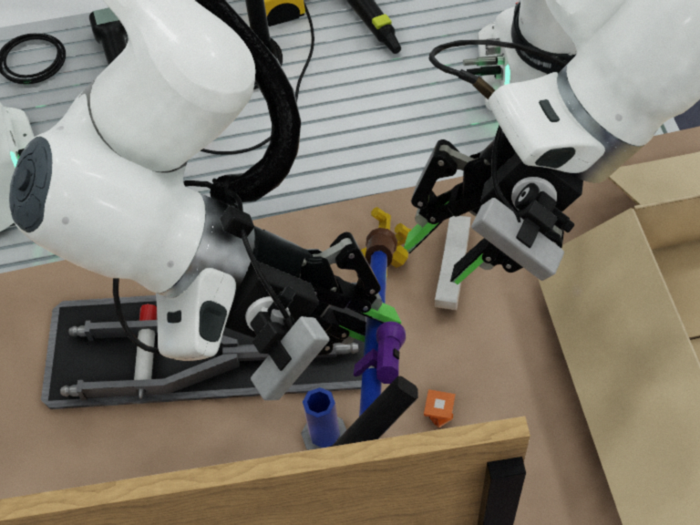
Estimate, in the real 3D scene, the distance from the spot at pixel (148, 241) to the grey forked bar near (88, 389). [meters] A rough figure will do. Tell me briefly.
Looks like 0.38 m.
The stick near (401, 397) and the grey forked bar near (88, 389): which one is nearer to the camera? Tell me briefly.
Should be the stick.
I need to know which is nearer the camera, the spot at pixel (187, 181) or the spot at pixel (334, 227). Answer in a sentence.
The nearer one is the spot at pixel (187, 181).
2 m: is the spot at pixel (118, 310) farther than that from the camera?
No
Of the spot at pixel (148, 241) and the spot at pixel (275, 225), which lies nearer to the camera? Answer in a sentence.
It looks like the spot at pixel (148, 241) is nearer.
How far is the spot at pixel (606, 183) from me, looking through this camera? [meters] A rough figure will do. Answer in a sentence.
That's 1.25 m.
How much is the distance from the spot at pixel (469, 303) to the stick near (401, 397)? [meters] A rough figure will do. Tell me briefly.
approx 0.39 m
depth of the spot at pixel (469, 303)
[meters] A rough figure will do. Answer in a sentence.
It's roughly 1.17 m from the lens.
